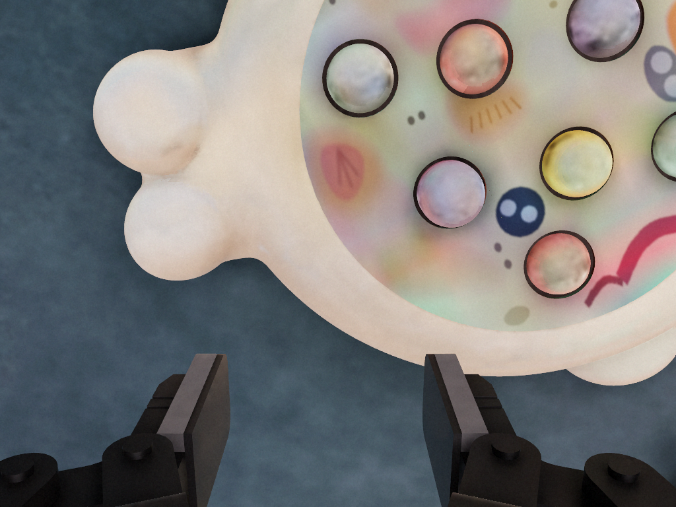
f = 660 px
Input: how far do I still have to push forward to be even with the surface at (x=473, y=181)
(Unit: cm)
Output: Approx. 5.8 cm.
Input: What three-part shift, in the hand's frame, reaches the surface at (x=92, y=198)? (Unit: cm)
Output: Left by 9.4 cm, up by 2.3 cm, forward by 11.6 cm.
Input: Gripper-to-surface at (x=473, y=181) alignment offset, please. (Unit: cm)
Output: Right by 4.4 cm, up by 4.1 cm.
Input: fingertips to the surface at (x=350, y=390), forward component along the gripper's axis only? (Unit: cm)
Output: Approx. 11.2 cm.
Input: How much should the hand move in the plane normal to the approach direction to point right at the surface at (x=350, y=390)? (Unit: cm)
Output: Right by 0.8 cm, down by 6.0 cm.
